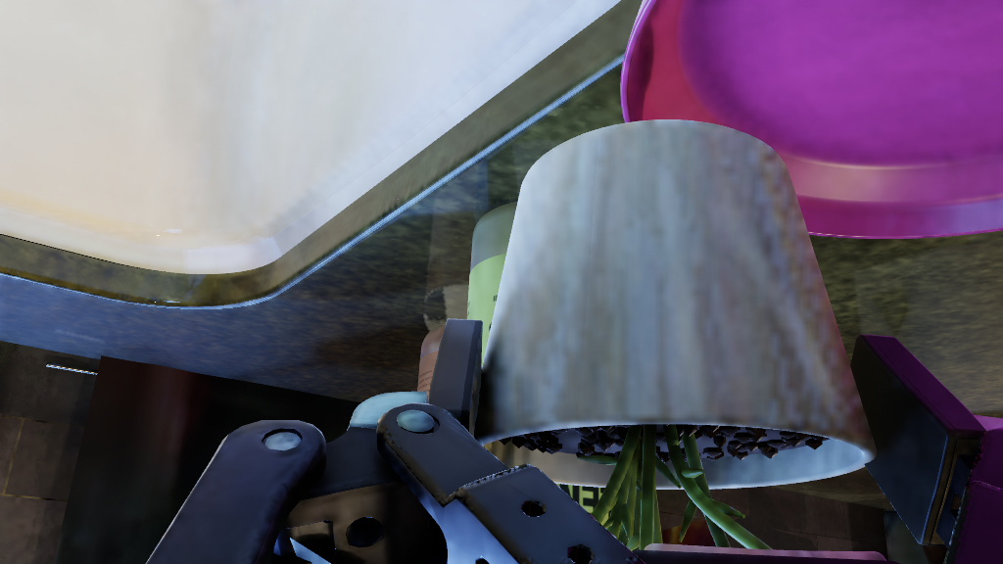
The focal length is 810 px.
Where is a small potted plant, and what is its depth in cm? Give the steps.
Pixel: (624, 257)
Opposite edges: (578, 136), (696, 509)
Size in the image = √((696 − 578)² + (509 − 136)²) = 391 px
Real size ≈ 7.4 cm
Distance = focal length × real size ÷ size in the image = 810 × 7.4 ÷ 391 = 15.3 cm
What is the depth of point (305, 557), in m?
0.114
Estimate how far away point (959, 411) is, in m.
0.132
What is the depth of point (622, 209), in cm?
14.8
